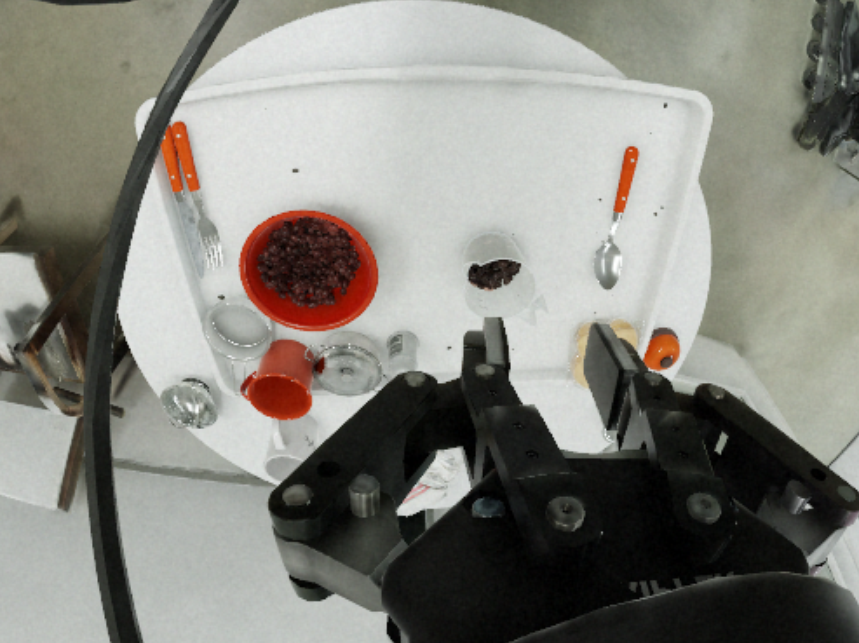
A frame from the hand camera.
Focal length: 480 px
Operator: How much reach is still needed along the approach axis to get level with the red bowl located at (x=335, y=314)? Use centimetres. Tell me briefly.
Robot: About 38 cm.
Operator: Camera view: the red bowl located at (x=335, y=314) left or right of the gripper? Answer in a sentence.
Robot: The answer is left.
Operator: Does the spot at (x=283, y=257) appear on the right-hand side relative to the gripper? Answer yes or no.
Robot: no
